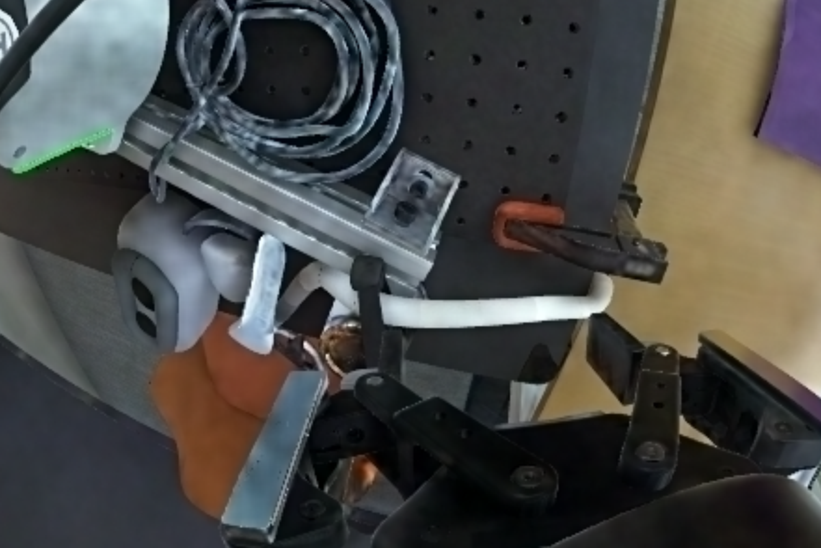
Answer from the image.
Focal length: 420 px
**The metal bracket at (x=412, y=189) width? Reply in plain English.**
Somewhere near 1.6 in.

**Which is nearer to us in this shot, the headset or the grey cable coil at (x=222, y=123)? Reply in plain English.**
The nearer one is the grey cable coil.

